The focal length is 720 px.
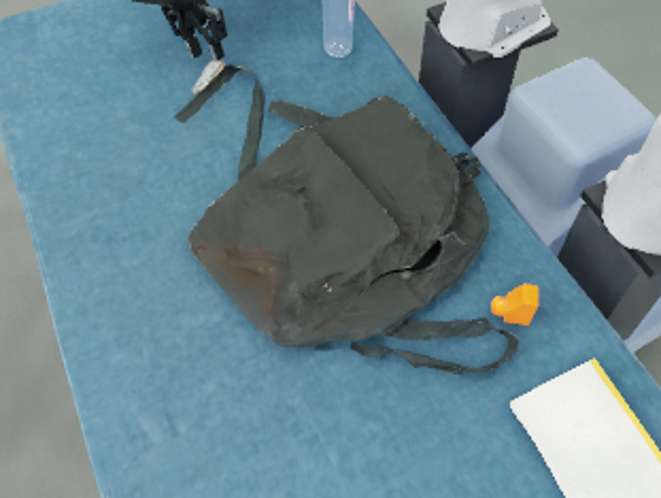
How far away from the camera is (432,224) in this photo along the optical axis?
1.08 m

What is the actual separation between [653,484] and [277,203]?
0.64 metres

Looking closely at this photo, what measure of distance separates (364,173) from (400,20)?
1558 mm

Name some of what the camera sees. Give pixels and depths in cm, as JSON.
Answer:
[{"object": "white booklet", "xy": [611, 450], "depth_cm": 96.2}, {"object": "dark grey backpack", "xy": [387, 190], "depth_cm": 111.2}, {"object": "clear water bottle", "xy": [336, 13], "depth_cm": 123.5}]

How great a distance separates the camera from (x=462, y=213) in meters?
1.12

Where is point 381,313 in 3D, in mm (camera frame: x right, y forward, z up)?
(75, 1042, -84)

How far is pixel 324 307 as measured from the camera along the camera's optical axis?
1051 mm

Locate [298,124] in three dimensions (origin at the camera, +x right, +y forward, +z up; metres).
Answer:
(-0.055, 1.244, 0.227)

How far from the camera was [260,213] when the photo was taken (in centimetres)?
112.6

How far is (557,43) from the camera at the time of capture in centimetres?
243.9

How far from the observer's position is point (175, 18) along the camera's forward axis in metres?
1.26

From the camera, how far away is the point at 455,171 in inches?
43.98

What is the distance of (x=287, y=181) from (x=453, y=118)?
18.68 inches

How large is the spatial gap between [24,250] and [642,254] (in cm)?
164.2

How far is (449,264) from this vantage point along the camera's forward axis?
1.05 meters
